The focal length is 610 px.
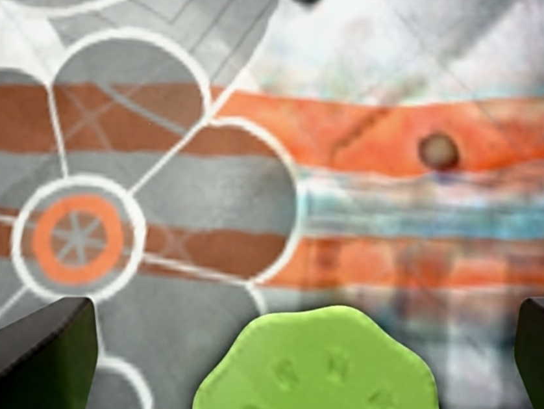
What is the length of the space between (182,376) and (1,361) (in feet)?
0.193

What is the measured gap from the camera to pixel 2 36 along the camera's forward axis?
0.135m

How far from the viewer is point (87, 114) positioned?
0.429 feet

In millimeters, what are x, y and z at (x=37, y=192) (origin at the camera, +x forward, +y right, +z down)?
(127, -49, -3)

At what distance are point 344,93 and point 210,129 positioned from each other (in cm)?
3.0

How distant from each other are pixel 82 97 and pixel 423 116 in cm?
7.4

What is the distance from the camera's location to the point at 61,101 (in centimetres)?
13.1

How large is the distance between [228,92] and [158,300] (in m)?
0.047

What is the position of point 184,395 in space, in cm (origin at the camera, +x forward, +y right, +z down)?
(11.8, -1.7, 3.7)

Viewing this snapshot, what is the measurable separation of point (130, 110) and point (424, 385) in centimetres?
8.1

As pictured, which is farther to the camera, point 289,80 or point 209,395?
point 289,80

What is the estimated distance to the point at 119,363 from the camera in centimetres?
12.0

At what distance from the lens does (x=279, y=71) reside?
133 mm

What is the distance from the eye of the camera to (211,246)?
12.5cm

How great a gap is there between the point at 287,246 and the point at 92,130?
49 mm

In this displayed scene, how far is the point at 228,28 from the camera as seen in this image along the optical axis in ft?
0.448

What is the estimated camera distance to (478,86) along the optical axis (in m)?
0.134

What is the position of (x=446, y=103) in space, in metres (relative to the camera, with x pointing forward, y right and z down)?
(0.132, 0.038, -0.022)

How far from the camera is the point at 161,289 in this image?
4.83 inches

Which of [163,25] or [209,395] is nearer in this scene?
[209,395]
